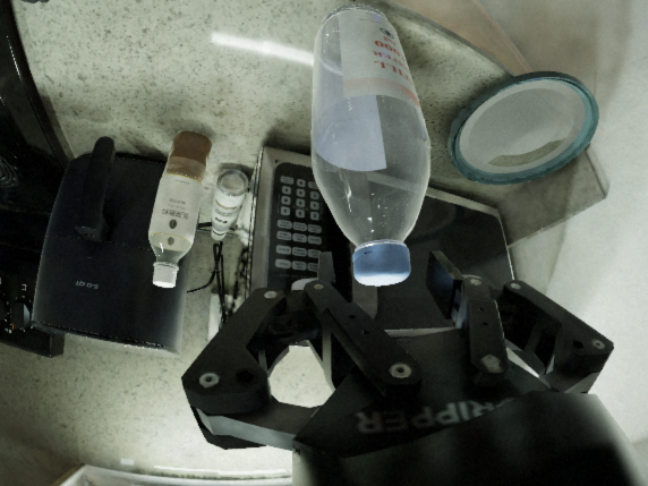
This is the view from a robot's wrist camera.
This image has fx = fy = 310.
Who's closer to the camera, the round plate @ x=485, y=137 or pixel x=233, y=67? Pixel x=233, y=67
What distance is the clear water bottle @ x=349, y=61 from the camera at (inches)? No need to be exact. 7in
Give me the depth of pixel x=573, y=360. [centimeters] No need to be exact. 7cm
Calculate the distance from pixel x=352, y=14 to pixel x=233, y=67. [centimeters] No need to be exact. 15cm
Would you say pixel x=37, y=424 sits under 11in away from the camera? Nope
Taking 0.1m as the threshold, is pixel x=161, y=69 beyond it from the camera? Yep
